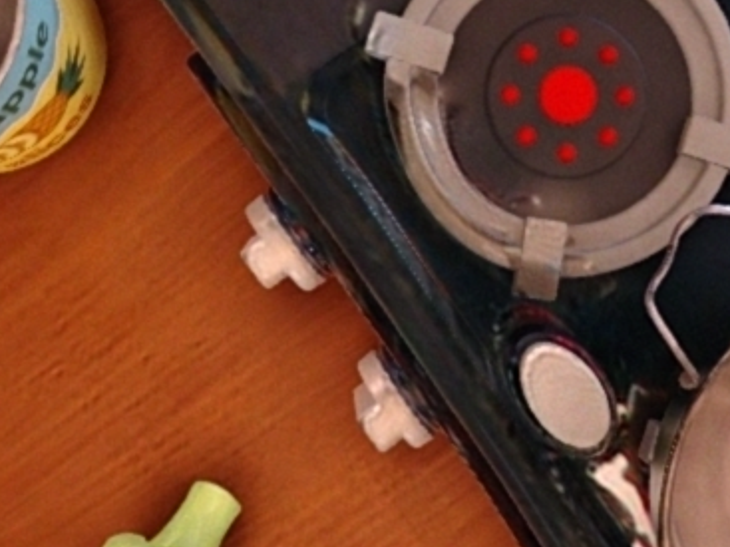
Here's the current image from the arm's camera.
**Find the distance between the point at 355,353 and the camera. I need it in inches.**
9.8 inches.

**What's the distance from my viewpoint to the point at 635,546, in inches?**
8.2 inches.

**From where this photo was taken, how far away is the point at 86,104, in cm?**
24.0 centimeters.

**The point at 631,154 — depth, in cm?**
19.8 centimeters.

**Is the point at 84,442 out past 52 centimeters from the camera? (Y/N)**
N.

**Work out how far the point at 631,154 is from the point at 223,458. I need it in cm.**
13.6 centimeters.

